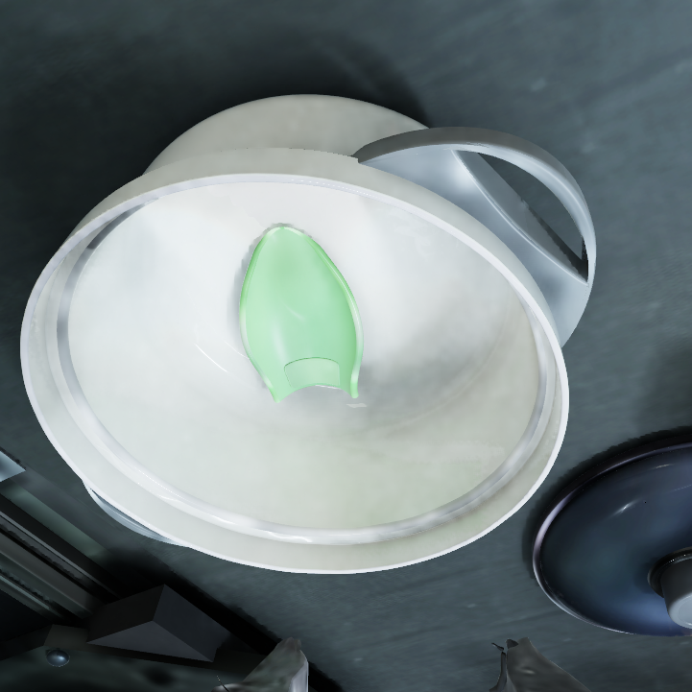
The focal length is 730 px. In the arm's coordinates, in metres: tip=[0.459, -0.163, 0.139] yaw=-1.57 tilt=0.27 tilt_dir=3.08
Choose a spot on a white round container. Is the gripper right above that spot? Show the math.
White round container: pixel (330, 494)
Spot straight below the gripper: (417, 274)
Error right in the image ≈ -0.025 m
Error up in the image ≈ -0.055 m
Image right, in the arm's axes = (cos(yaw), sin(yaw)) = (cos(-1.57), sin(-1.57)) = (0.001, -1.000)
Image up, in the arm's axes = (-sin(yaw), cos(yaw)) = (1.000, 0.001)
Move = error right * image right + error up * image up = -0.025 * (0.001, -1.000) + (-0.055) * (1.000, 0.001) = (-0.055, 0.025) m
New position = tip + move = (0.459, -0.163) + (-0.055, 0.025) = (0.404, -0.138) m
Length of the move = sqrt((-0.055)^2 + 0.025^2) = 0.060 m
Lined up (within 0.02 m)? 0.060 >= 0.02, so no
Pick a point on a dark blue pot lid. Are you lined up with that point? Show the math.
Dark blue pot lid: pixel (589, 550)
Spot straight below the gripper: (417, 274)
Error right in the image ≈ 0.063 m
Error up in the image ≈ -0.111 m
Image right, in the arm's axes = (cos(yaw), sin(yaw)) = (cos(-1.57), sin(-1.57)) = (0.001, -1.000)
Image up, in the arm's axes = (-sin(yaw), cos(yaw)) = (1.000, 0.001)
Move = error right * image right + error up * image up = 0.063 * (0.001, -1.000) + (-0.111) * (1.000, 0.001) = (-0.111, -0.063) m
New position = tip + move = (0.459, -0.163) + (-0.111, -0.063) = (0.348, -0.226) m
Length of the move = sqrt((-0.111)^2 + (-0.063)^2) = 0.128 m
Lined up (within 0.02 m)? 0.128 >= 0.02, so no
